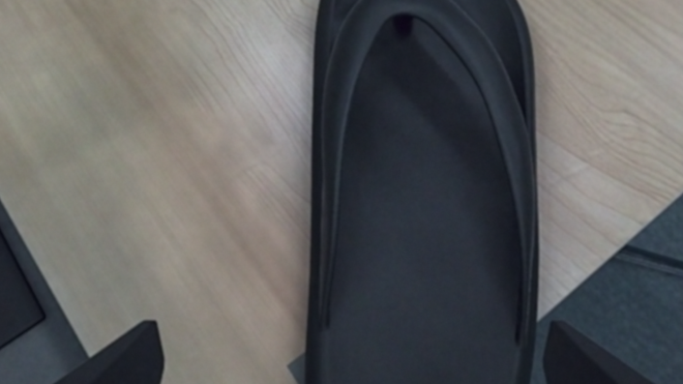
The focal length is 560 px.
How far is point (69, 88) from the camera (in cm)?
30.2
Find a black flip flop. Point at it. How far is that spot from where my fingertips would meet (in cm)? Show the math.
Where the fingertips would meet: pixel (353, 339), depth ~ 13.0 cm
Black flip flop: pixel (411, 34), depth ~ 29.2 cm
Forward = object depth - fingertip depth = 29.2 - 13.0 = 16.2 cm
Right of the fingertips ~ 3.1 cm
Down from the fingertips ~ -11.0 cm
Distance = sqrt(forward**2 + right**2 + down**2) = sqrt(16.2**2 + 3.1**2 + (-11.0)**2) = 19.8 cm
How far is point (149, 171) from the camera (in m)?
0.283
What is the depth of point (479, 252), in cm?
24.5
